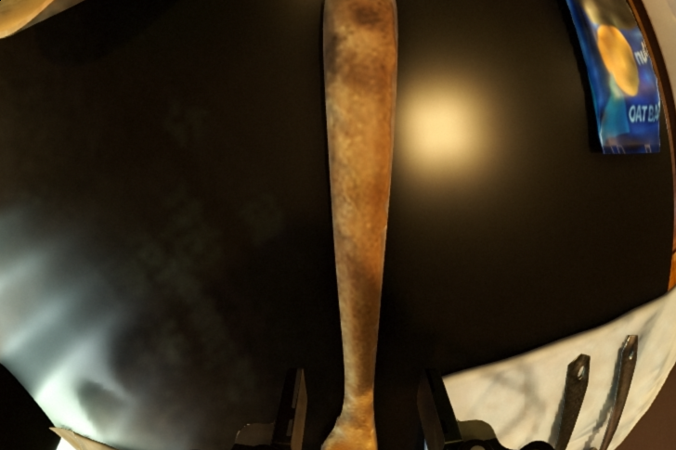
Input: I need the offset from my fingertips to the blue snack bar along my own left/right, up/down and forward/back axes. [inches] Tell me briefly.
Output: It's 4.8 inches right, 5.0 inches up and 0.4 inches forward.
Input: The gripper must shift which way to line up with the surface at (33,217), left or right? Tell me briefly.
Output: Hmm, left.
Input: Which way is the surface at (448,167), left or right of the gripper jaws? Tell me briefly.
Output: Right, I think.
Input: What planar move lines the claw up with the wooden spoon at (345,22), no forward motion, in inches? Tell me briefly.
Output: 0.3 inches left and 5.4 inches up in the gripper frame.
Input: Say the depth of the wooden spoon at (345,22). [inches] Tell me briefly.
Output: Somewhere near 3.2 inches.
